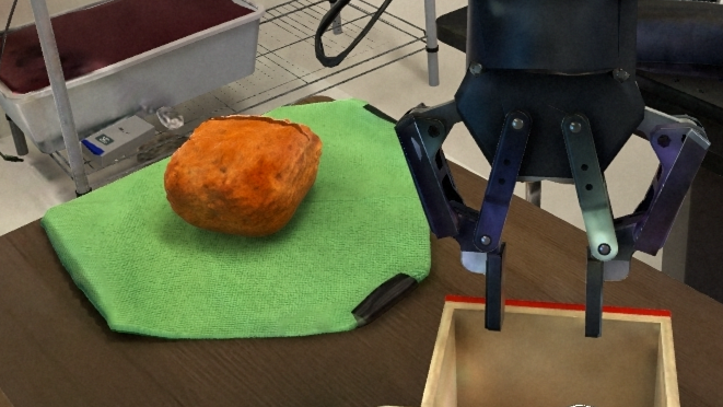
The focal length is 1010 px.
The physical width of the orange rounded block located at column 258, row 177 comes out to 10.7cm.
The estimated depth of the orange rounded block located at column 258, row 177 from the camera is 70.6cm.
